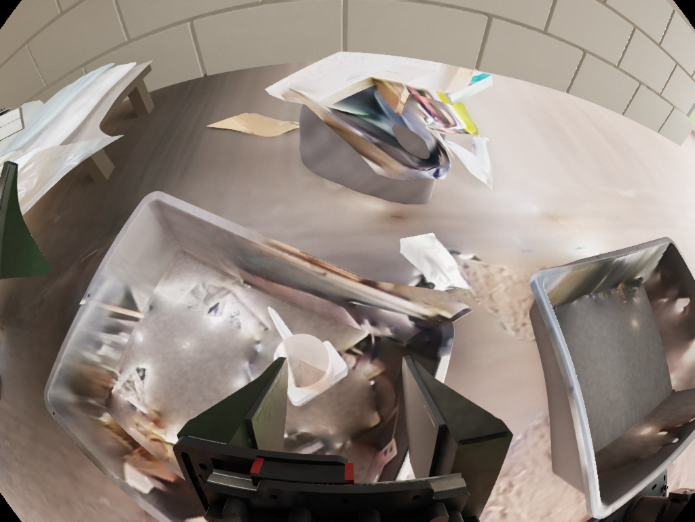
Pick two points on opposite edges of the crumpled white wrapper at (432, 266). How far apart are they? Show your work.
Real span ≈ 4.1 cm
Edge pixels: (423, 274), (449, 252)
Apparent span = √((449 − 423)² + (274 − 252)²) = 34 px
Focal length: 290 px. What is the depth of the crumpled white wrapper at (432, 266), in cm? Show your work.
Distance from the camera = focal length × real span / apparent span = 290 × 4.1 / 34 = 35.0 cm
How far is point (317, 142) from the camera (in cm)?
38.4
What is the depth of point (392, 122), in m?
0.31
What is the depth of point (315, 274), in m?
0.26
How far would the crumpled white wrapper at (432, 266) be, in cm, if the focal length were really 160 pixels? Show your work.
Distance from the camera = focal length × real span / apparent span = 160 × 4.1 / 34 = 19.3 cm
